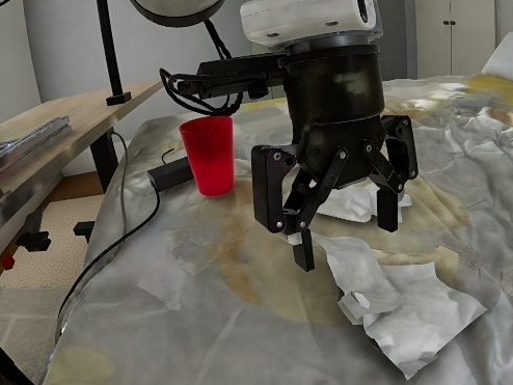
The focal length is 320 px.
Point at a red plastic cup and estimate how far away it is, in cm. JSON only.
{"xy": [215, 154], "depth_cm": 43.4}
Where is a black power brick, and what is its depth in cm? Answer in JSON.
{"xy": [183, 172], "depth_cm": 52.6}
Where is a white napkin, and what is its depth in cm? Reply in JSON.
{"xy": [420, 312], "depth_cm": 21.8}
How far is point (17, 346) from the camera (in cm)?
87.5
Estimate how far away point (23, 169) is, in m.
0.45
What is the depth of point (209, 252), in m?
0.38
